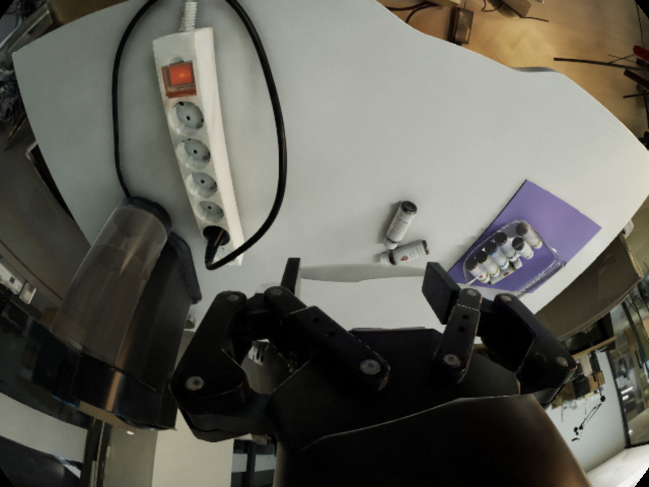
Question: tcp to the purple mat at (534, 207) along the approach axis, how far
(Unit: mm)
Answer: Close to 187 millimeters.

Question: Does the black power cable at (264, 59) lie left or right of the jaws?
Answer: left

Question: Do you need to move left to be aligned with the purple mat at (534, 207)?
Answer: no

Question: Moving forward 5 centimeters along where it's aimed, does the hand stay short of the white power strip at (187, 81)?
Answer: yes

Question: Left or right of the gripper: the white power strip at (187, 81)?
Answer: I'd say left.

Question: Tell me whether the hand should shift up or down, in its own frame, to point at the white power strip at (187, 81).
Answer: Shift up.

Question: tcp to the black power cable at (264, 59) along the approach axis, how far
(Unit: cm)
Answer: Something like 9 centimeters.

